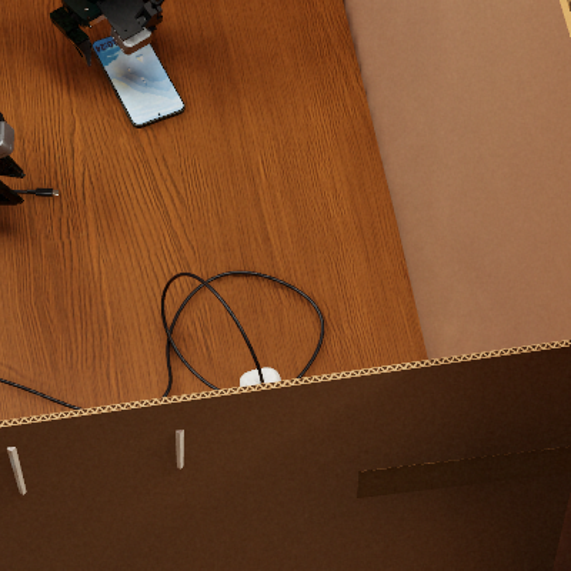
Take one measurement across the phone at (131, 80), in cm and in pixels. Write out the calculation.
Physical size ≈ 7.9 cm
Opposite edges: (112, 91), (162, 64)
Apparent size = √((162 − 112)² + (91 − 64)²) = 57 px
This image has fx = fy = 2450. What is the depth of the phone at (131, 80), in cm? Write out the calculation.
Depth = focal length × physical size / apparent size = 2450 × 7.9 / 57 = 339.6 cm
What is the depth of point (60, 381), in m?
3.020
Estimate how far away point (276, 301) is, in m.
3.071
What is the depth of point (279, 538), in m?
2.283
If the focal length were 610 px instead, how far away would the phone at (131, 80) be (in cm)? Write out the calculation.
Depth = focal length × physical size / apparent size = 610 × 7.9 / 57 = 84.5 cm
